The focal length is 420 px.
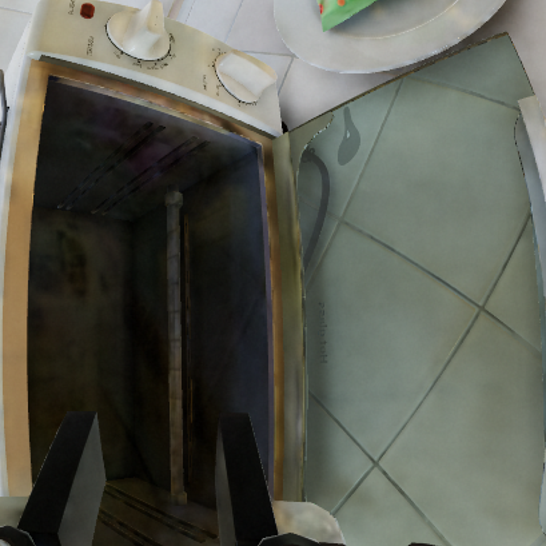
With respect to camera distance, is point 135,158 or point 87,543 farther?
point 135,158

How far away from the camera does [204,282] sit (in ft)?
1.06

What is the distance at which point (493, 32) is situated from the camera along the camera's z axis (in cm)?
21.1

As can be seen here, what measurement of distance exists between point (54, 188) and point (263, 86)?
193mm

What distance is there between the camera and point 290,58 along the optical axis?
33.1 cm

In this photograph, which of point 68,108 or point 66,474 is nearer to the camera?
point 66,474

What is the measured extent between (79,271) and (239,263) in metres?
0.17

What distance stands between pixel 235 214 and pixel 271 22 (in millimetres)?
202

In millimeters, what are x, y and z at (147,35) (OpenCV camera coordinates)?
(-60, -133, 199)

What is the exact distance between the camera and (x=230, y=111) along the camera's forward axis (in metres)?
0.26

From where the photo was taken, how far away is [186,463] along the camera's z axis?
0.31 meters

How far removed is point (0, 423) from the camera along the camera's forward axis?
0.14 meters

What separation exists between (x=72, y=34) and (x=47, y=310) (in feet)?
0.80

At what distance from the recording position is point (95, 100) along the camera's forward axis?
0.22 m

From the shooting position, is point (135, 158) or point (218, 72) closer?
point (218, 72)

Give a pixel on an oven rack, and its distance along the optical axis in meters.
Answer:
(0,72), 0.168 meters

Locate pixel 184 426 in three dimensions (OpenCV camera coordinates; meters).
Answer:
(-0.070, 0.124, 0.319)

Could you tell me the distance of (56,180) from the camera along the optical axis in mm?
307
